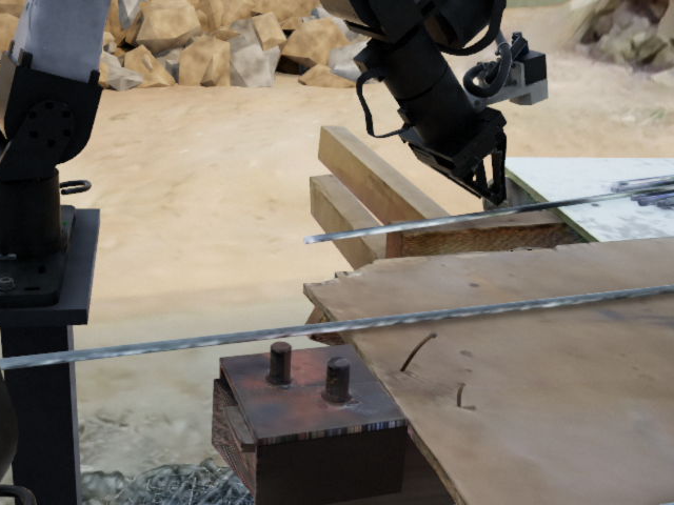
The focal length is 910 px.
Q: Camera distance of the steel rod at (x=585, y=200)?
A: Approximately 38.0 inches.
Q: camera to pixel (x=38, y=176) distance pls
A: Approximately 26.1 inches.
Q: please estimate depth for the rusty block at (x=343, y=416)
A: Approximately 20.6 inches.
